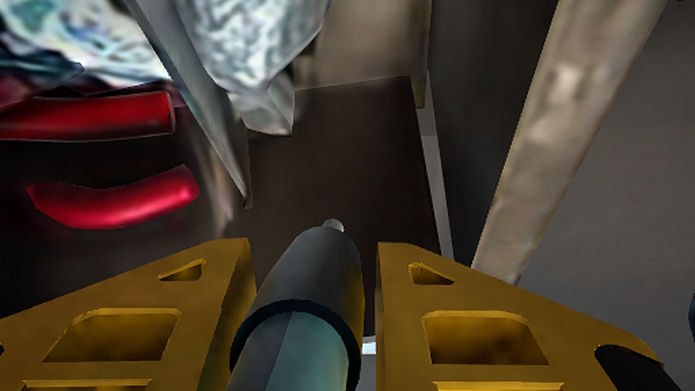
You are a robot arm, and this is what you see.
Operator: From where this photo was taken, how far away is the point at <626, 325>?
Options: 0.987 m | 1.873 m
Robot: 1.873 m
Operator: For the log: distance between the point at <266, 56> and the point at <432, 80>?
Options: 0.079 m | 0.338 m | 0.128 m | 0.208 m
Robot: 0.079 m
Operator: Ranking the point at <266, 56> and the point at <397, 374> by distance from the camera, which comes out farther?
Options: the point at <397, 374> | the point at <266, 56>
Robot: the point at <266, 56>
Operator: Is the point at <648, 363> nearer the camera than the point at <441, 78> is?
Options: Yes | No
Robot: Yes
